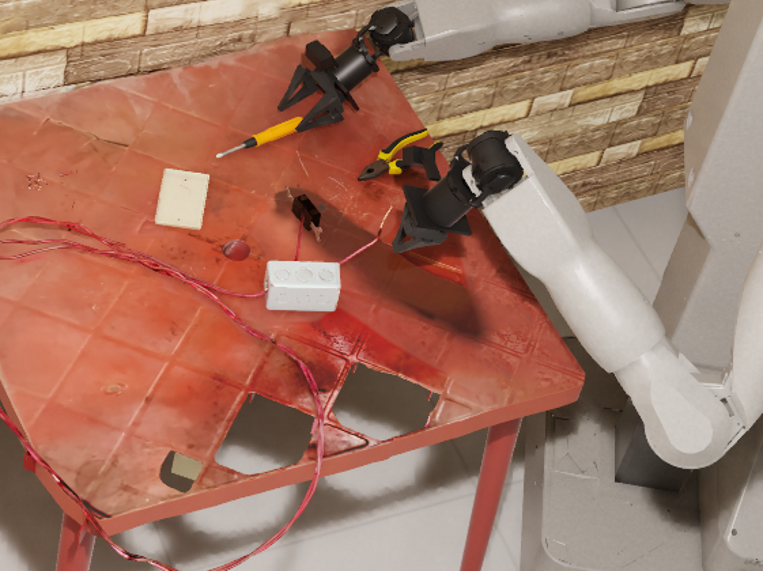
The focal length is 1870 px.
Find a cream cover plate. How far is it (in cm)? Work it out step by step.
Position in the image: (169, 199)
Edge pixels: (159, 195), (205, 203)
Size in pixels = √((205 − 159)² + (203 − 195)²) = 47 px
Physical size ≈ 7.2 cm
Depth = focal length × physical size / size in pixels = 1870 × 7.2 / 47 = 286.5 cm
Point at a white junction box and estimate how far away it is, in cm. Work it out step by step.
Position in the image: (312, 283)
Edge pixels: (301, 261), (301, 310)
Size in pixels = 310 − 261 = 49 px
Physical size ≈ 7.5 cm
Depth = focal length × physical size / size in pixels = 1870 × 7.5 / 49 = 286.2 cm
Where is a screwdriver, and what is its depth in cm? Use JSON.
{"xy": [283, 129], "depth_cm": 300.3}
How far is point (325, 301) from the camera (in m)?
2.761
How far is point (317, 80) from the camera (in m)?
2.985
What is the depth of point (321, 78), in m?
2.987
